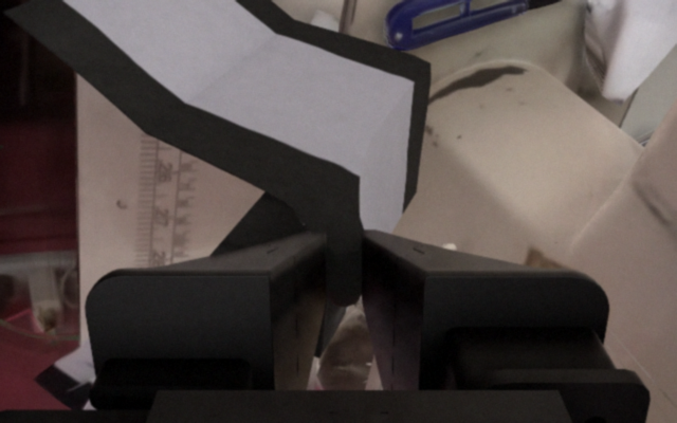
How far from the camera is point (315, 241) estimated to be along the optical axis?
6.10 inches

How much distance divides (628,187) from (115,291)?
0.549ft

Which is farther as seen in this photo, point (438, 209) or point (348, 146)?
point (438, 209)

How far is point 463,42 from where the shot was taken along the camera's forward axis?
0.340 m

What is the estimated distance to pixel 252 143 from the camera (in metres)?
0.205

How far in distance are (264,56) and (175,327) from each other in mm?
151

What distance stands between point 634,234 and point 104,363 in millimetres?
166

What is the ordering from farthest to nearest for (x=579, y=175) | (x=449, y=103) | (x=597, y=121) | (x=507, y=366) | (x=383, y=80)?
(x=449, y=103)
(x=597, y=121)
(x=579, y=175)
(x=383, y=80)
(x=507, y=366)

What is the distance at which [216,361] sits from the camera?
11.5 cm

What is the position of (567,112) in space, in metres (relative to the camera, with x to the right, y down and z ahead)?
(0.098, -0.042, 0.310)

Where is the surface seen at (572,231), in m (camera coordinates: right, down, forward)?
(0.083, 0.007, 0.255)

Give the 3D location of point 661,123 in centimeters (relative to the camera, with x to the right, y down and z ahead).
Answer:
(9.5, -2.6, 21.3)

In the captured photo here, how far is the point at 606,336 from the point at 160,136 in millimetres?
150

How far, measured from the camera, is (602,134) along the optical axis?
0.296 m

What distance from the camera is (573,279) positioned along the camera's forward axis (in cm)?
11.0

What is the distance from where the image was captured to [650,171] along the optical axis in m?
0.214

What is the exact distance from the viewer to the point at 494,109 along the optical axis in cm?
31.9

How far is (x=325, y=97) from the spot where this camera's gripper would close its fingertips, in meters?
0.064

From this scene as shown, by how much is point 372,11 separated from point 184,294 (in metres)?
0.230

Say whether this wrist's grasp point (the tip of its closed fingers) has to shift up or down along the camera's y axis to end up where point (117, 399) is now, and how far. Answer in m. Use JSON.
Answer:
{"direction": "down", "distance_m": 0.021}

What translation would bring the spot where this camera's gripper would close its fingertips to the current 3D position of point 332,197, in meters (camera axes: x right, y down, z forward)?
(-0.004, -0.012, 0.003)

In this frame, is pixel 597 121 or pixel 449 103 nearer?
pixel 597 121

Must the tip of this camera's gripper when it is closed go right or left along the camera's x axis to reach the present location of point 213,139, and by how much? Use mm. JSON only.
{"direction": "left", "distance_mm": 38}

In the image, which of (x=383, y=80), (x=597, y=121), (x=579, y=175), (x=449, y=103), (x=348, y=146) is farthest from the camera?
(x=449, y=103)

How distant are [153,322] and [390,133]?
138 mm

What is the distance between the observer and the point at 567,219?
10.30 inches

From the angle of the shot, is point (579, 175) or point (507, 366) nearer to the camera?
point (507, 366)
